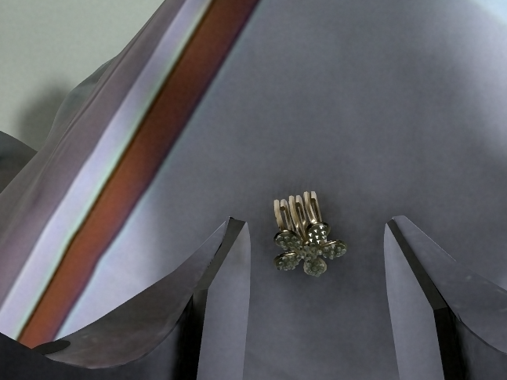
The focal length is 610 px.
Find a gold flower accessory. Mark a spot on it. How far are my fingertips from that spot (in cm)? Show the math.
Where the fingertips would meet: at (313, 214), depth ≈ 14.6 cm
Gold flower accessory: at (306, 239), depth ≈ 15.4 cm
Ahead = object depth − fingertip depth = 15.4 − 14.6 = 0.8 cm
Right of the fingertips ≈ -0.2 cm
Down from the fingertips ≈ 0.6 cm
Total distance = √(ahead² + right² + down²) = √(0.8² + (-0.2)² + 0.6²) = 1.0 cm
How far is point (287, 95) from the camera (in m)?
0.150
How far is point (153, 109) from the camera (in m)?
0.151
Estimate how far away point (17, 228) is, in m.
0.175
